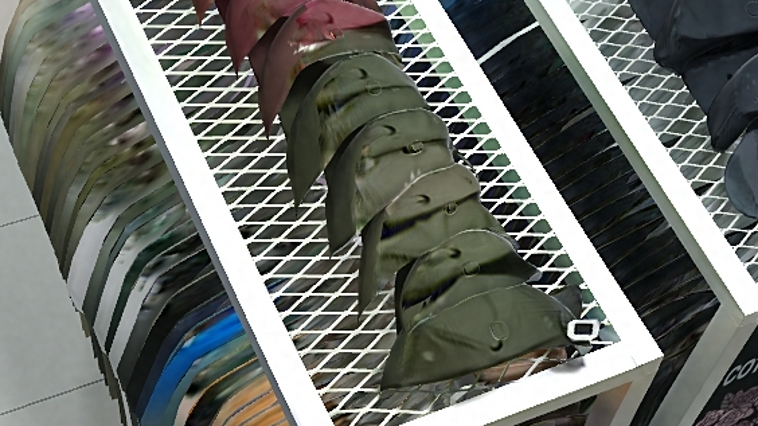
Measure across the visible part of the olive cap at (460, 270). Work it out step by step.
Real size: about 6.5 cm
Edge pixels: (448, 239), (470, 296)
Apparent size = sqrt((470 - 448)^2 + (296 - 239)^2) = 61 px
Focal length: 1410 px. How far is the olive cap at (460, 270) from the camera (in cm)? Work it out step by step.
Depth = focal length * real size / apparent size = 1410 * 6.5 / 61 = 150.2 cm
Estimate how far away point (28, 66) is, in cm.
196.8
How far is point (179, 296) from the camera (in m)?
1.763
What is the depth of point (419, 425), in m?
1.423
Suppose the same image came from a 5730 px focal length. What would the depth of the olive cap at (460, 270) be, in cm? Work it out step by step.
Depth = focal length * real size / apparent size = 5730 * 6.5 / 61 = 610.6 cm
